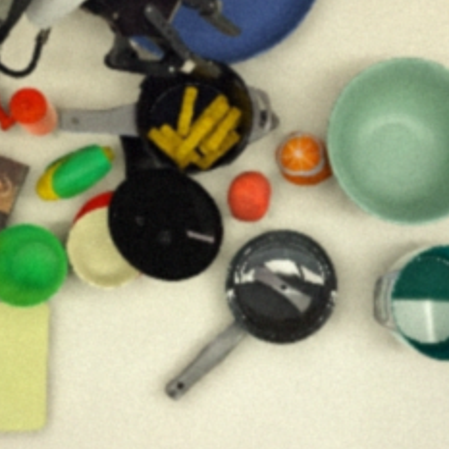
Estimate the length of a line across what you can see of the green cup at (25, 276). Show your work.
True span ≈ 7.9 cm
Edges: (25, 224), (25, 308)
Apparent span = 308 − 224 = 84 px
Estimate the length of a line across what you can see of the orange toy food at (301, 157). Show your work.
True span ≈ 5.7 cm
Edges: (295, 131), (309, 184)
Apparent span = √((309 − 295)² + (184 − 131)²) = 55 px
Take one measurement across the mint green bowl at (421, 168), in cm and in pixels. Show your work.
True span ≈ 16.6 cm
Edges: (409, 58), (409, 224)
Apparent span = 224 − 58 = 166 px
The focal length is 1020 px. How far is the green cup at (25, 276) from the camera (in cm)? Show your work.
Depth = focal length × true span ÷ apparent span = 1020 × 7.9 ÷ 84 = 95.9 cm
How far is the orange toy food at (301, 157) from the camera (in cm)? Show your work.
Depth = focal length × true span ÷ apparent span = 1020 × 5.7 ÷ 55 = 105.7 cm
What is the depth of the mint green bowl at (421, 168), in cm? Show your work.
Depth = focal length × true span ÷ apparent span = 1020 × 16.6 ÷ 166 = 102.0 cm
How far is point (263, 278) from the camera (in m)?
1.01
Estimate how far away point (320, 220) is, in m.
1.07
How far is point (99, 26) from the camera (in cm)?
106.9
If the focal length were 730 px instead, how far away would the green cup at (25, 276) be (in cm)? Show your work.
Depth = focal length × true span ÷ apparent span = 730 × 7.9 ÷ 84 = 68.7 cm
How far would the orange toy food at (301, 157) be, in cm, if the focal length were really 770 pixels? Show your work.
Depth = focal length × true span ÷ apparent span = 770 × 5.7 ÷ 55 = 79.8 cm
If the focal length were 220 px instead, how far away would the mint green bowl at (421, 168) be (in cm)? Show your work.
Depth = focal length × true span ÷ apparent span = 220 × 16.6 ÷ 166 = 22.0 cm
